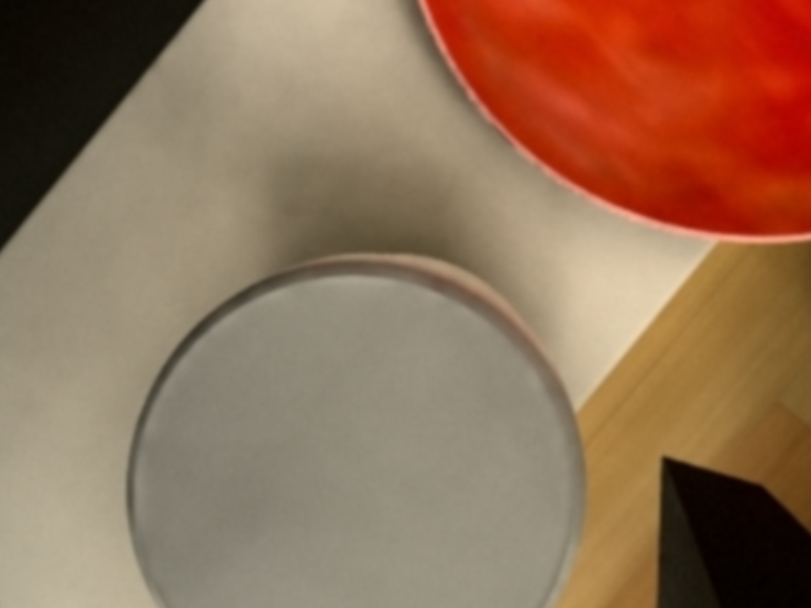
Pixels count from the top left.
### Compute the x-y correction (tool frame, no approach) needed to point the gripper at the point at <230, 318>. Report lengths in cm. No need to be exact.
left by 1 centimetre, up by 2 centimetres

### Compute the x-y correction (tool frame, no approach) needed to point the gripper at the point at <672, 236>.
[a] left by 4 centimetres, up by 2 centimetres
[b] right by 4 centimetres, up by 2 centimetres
b

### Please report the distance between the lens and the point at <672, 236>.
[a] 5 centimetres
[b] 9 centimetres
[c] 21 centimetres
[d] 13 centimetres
d

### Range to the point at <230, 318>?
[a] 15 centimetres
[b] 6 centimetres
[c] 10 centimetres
c

